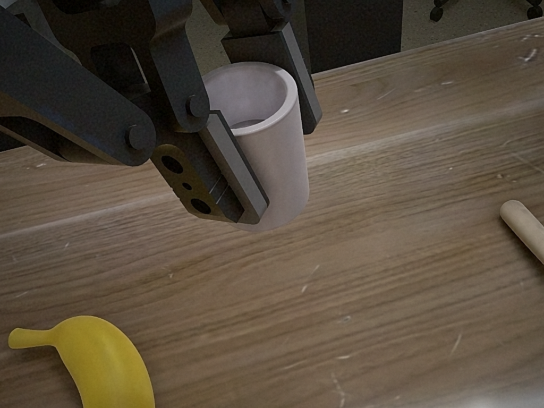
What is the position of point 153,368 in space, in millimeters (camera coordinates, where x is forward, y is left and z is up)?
(306, 72, -100)

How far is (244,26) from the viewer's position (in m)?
0.149

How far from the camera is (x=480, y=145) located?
38.6 cm

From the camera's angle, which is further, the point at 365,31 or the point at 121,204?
the point at 365,31

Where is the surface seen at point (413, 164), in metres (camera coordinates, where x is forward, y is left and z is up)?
(0.384, -0.108, 0.030)

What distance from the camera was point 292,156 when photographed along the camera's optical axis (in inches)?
5.89

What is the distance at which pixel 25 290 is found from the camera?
36.0cm

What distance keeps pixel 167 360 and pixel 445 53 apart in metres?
0.365

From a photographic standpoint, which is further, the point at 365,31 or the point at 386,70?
the point at 365,31

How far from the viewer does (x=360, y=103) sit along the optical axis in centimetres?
44.0

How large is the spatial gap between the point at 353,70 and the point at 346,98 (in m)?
0.042

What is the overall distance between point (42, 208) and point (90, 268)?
86 millimetres

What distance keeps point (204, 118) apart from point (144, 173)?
316 millimetres

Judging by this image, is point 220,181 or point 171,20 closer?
point 171,20

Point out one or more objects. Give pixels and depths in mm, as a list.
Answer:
- yellow toy banana (122, 383): 266 mm

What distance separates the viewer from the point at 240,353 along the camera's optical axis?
304 millimetres

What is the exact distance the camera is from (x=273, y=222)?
164 millimetres

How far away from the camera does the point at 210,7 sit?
0.490 feet
